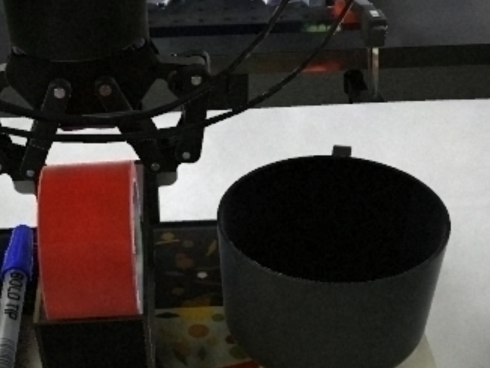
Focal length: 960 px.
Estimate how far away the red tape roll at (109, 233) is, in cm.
52.1
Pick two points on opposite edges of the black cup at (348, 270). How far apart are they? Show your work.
Actual size ≈ 11.8 cm
Edges: (218, 236), (434, 293)
Apparent size = sqrt((434 - 218)^2 + (293 - 236)^2) = 223 px
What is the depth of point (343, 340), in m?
0.502
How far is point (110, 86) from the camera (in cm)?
51.4
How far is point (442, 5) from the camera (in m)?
0.961
